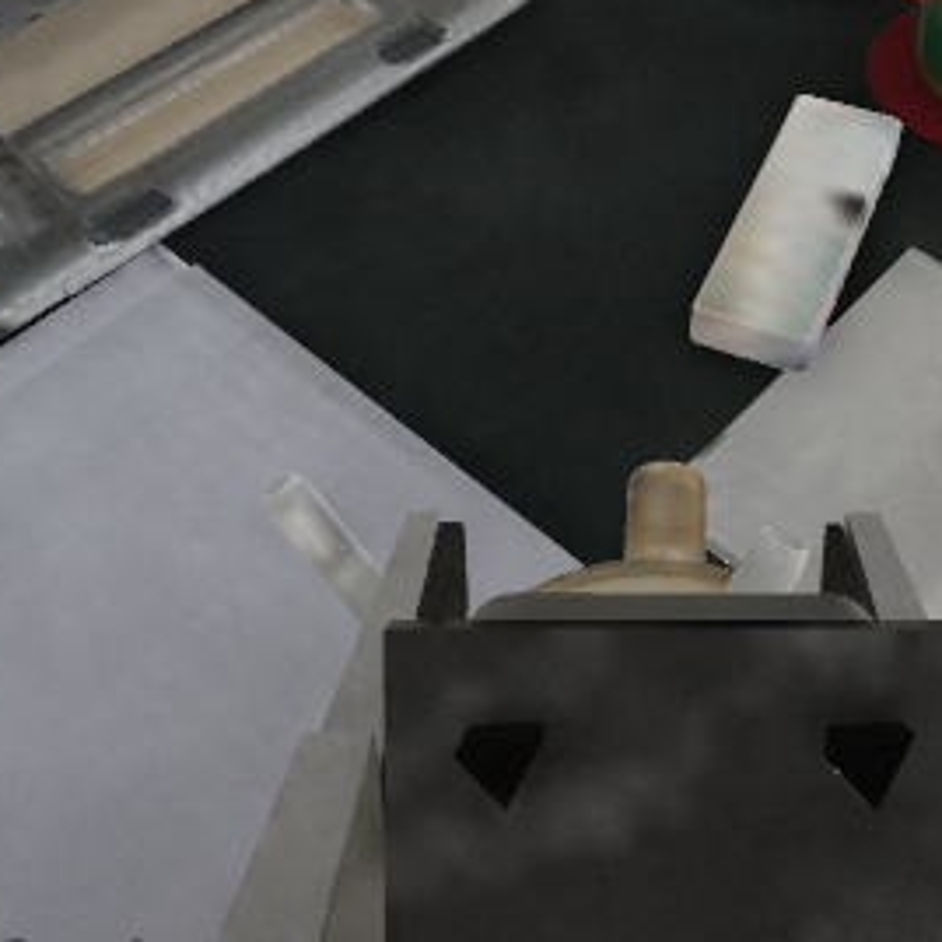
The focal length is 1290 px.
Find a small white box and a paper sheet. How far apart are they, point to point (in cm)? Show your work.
Small white box: at (803, 190), depth ≈ 39.8 cm
Paper sheet: at (82, 316), depth ≈ 38.4 cm
Gap in the image plane ≈ 22.0 cm
Depth gap = 39.8 - 38.4 = 1.4 cm
Total distance = √(gap in the image plane² + depth gap²) = √(22.0² + 1.4²) = 22.0 cm
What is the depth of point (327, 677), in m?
0.311
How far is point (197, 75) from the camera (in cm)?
45.0
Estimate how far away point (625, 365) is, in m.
0.374
